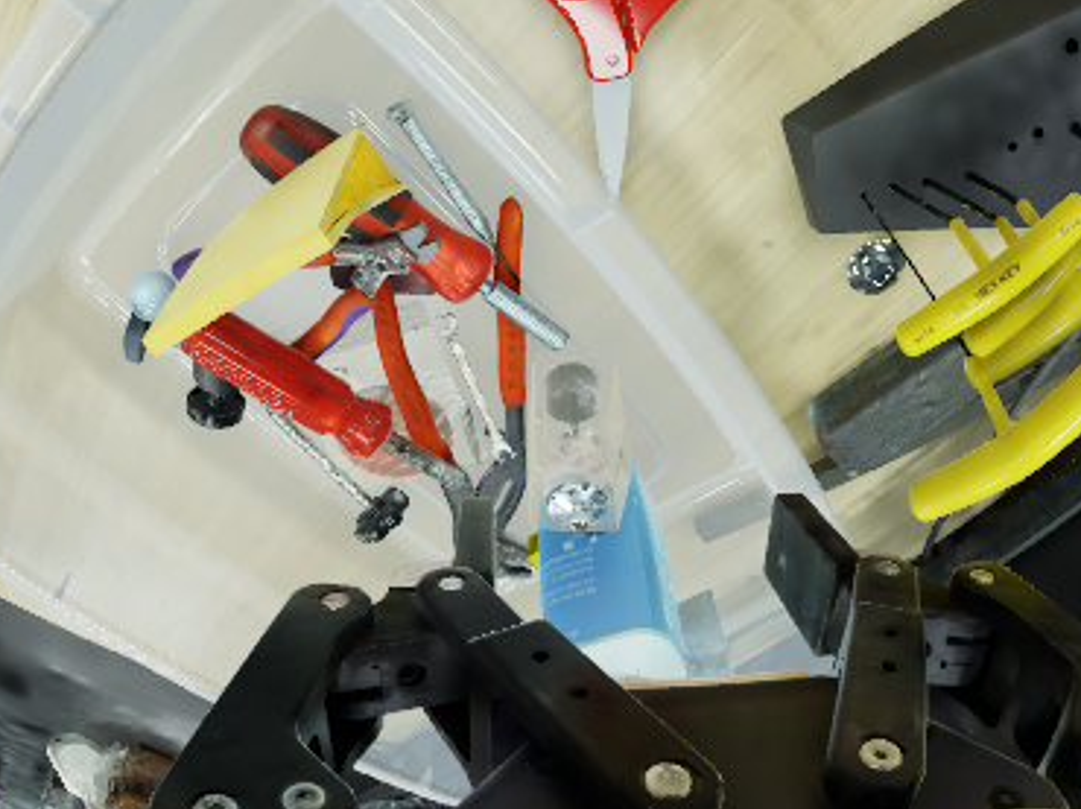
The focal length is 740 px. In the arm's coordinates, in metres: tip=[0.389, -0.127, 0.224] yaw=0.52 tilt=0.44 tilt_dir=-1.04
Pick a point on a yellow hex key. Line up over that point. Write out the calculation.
Yellow hex key: at (1029, 439)
Where the gripper would land: (577, 213)
Offset right in the picture ≈ 0.121 m
Offset up in the picture ≈ 0.012 m (as if seen from straight overhead; perspective puts the point's pixel below the landing spot)
Picture right, in the arm's axes = (cos(yaw), sin(yaw)) = (cos(0.52), sin(0.52)) = (0.868, 0.497)
Picture up, in the arm's axes = (-sin(yaw), cos(yaw)) = (-0.497, 0.868)
Move = offset right * picture right + offset up * picture up = 0.121 * (0.868, 0.497) + 0.012 * (-0.497, 0.868) = (0.099, 0.071) m
New position = tip + move = (0.389, -0.127) + (0.099, 0.071) = (0.488, -0.056) m
Distance to move = sqrt(0.099^2 + 0.071^2) = 0.122 m
Lined up before the move (within 0.02 m)? 0.122 >= 0.02, so no
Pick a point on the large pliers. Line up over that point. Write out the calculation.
Large pliers: at (407, 381)
Where the gripper would land: (577, 213)
Offset right in the picture ≈ -0.074 m
Offset up in the picture ≈ -0.077 m
Picture right, in the arm's axes = (cos(yaw), sin(yaw)) = (cos(0.52), sin(0.52)) = (0.868, 0.497)
Picture up, in the arm's axes = (-sin(yaw), cos(yaw)) = (-0.497, 0.868)
Move = offset right * picture right + offset up * picture up = -0.074 * (0.868, 0.497) + (-0.077) * (-0.497, 0.868) = (-0.026, -0.104) m
New position = tip + move = (0.389, -0.127) + (-0.026, -0.104) = (0.363, -0.231) m
Distance to move = sqrt((-0.026)^2 + (-0.104)^2) = 0.107 m
Lined up before the move (within 0.02 m)? 0.107 >= 0.02, so no
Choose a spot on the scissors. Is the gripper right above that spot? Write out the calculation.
Scissors: at (609, 36)
Where the gripper would land: (577, 213)
Offset right in the picture ≈ 0.009 m
Offset up in the picture ≈ 0.074 m
Picture right, in the arm's axes = (cos(yaw), sin(yaw)) = (cos(0.52), sin(0.52)) = (0.868, 0.497)
Picture up, in the arm's axes = (-sin(yaw), cos(yaw)) = (-0.497, 0.868)
Move = offset right * picture right + offset up * picture up = 0.009 * (0.868, 0.497) + 0.074 * (-0.497, 0.868) = (-0.029, 0.069) m
New position = tip + move = (0.389, -0.127) + (-0.029, 0.069) = (0.360, -0.058) m
Distance to move = sqrt((-0.029)^2 + 0.069^2) = 0.075 m
Lined up (within 0.02 m)? 0.075 >= 0.02, so no
